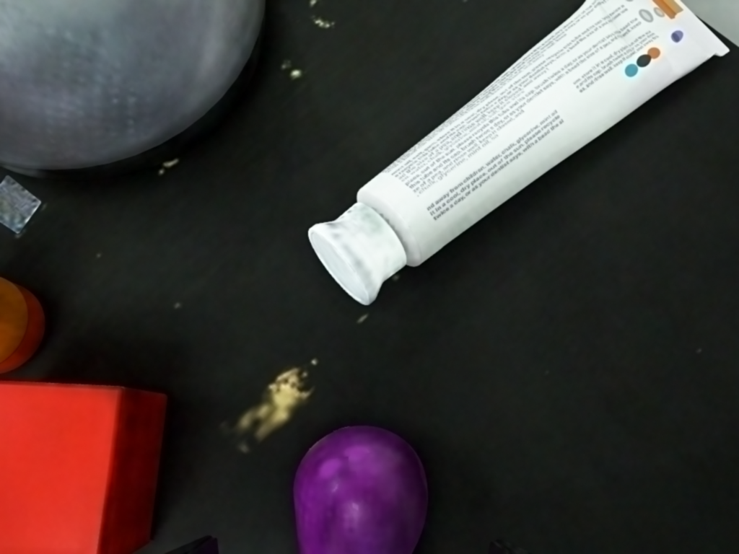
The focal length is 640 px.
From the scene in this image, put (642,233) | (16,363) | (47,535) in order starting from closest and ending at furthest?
(47,535) < (16,363) < (642,233)

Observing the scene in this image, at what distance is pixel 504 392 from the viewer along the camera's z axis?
0.225m

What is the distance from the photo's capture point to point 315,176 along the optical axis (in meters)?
0.242

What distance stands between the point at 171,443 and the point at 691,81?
24.2 centimetres

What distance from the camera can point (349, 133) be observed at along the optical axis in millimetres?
247

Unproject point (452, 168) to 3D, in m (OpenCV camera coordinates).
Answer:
(0.028, -0.036, 0.210)

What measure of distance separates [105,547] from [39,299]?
99 mm

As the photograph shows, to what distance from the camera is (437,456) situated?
8.64 inches

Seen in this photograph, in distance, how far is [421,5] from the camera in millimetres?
261

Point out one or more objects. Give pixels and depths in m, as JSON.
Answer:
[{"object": "white tube", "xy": [491, 153], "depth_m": 0.214}, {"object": "purple eggplant", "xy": [384, 475], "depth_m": 0.183}]

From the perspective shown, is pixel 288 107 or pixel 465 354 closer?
pixel 465 354

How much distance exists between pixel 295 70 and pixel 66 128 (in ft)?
0.300

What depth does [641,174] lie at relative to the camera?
246 millimetres

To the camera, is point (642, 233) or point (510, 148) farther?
point (642, 233)

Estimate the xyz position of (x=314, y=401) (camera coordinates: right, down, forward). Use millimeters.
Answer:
(-19, 44, 223)

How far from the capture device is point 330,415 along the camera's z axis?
222mm

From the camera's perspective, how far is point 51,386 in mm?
176

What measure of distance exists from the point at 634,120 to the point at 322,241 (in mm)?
137
